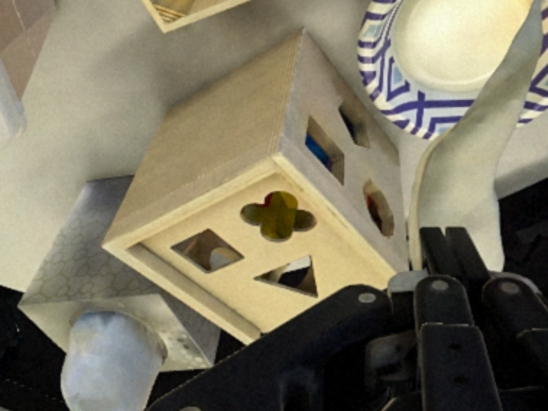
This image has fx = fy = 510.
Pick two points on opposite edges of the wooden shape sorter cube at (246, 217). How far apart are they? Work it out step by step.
True size ≈ 19.9 cm
Opposite edges: (150, 279), (383, 131)
Size in the image = √((383 - 150)² + (279 - 131)²) = 276 px
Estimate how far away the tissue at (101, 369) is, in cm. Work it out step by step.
True size ≈ 6.2 cm
Opposite edges: (66, 355), (151, 390)
Size in the image = √((151 - 66)² + (390 - 355)²) = 92 px
Depth = focal length × true size / size in the image = 510 × 6.2 / 92 = 34.4 cm
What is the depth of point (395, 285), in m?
0.134
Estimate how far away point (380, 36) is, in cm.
33.8
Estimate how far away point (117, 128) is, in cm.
42.7
